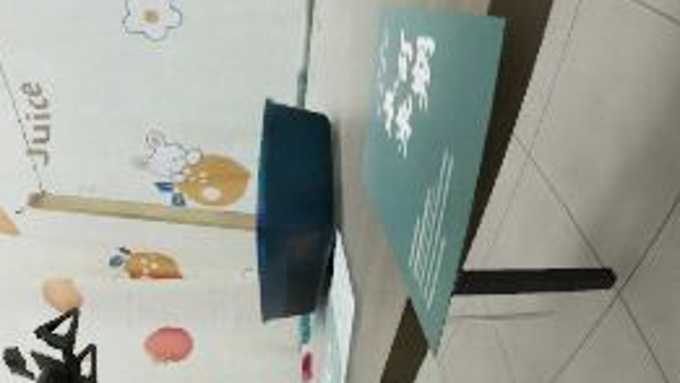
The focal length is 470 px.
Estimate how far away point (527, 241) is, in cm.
142.7
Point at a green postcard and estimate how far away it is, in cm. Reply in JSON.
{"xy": [439, 126], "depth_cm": 13.3}
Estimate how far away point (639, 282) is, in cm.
90.3
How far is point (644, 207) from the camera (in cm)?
89.5
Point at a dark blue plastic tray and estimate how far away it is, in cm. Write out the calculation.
Position in the image: (298, 173)
Edges: (255, 209), (336, 209)
Apparent size = 336 − 255 = 81 px
Real size ≈ 6.4 cm
Depth = focal length × real size ÷ apparent size = 470 × 6.4 ÷ 81 = 37.1 cm
